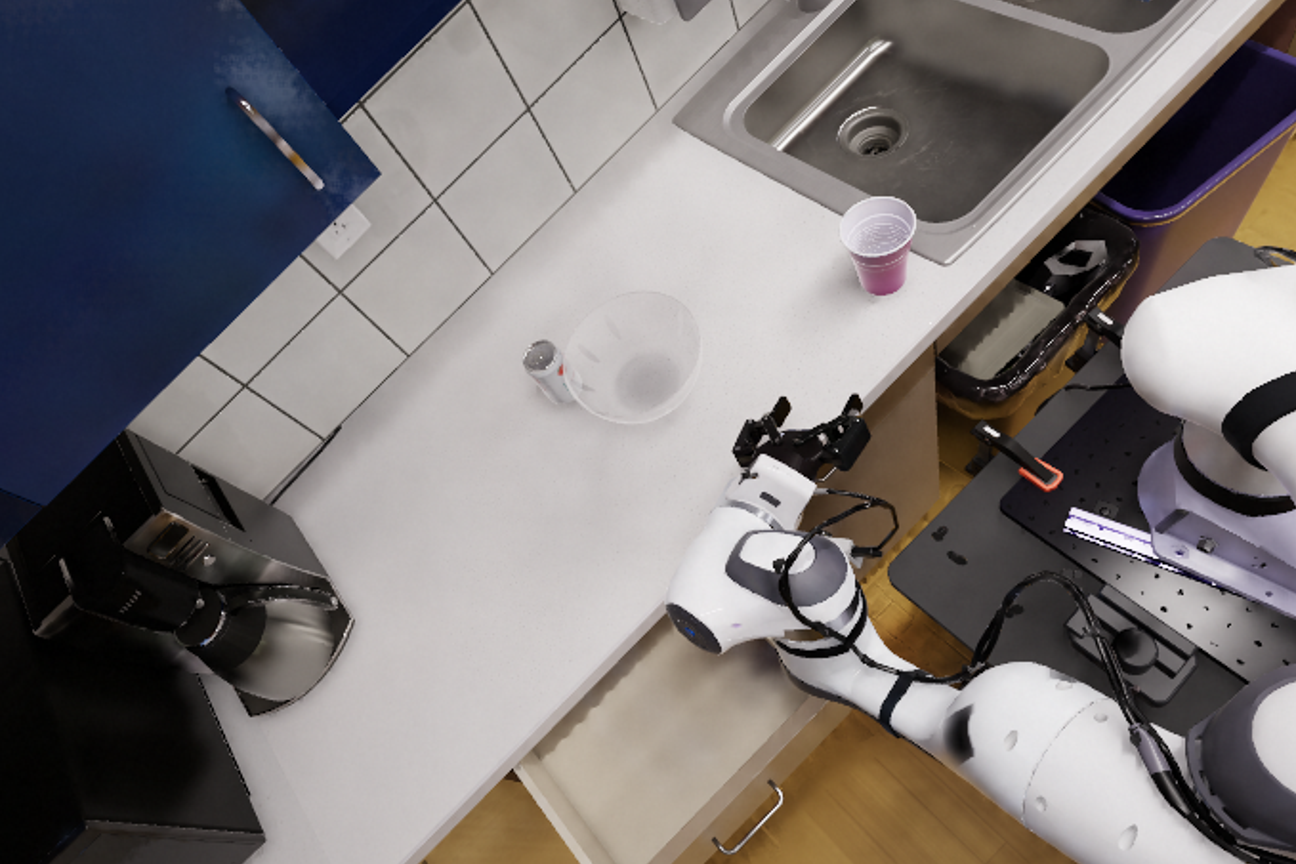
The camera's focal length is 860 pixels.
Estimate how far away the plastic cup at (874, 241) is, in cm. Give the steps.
Physical size ≈ 12.8 cm
Opposite edges: (865, 289), (883, 196)
Size in pixels = √((883 - 865)² + (289 - 196)²) = 95 px
Depth = focal length · physical size / size in pixels = 860 · 12.8 / 95 = 115.9 cm
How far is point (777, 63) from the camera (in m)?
1.425
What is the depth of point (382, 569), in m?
1.294
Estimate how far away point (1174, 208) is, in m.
1.419
